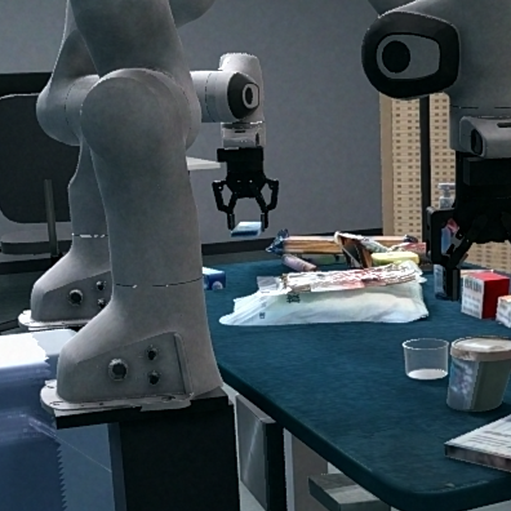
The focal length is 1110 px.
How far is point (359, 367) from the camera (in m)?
1.496
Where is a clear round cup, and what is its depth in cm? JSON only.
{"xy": [429, 359], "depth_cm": 140.4}
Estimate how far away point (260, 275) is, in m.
2.235
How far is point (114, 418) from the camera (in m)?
1.294
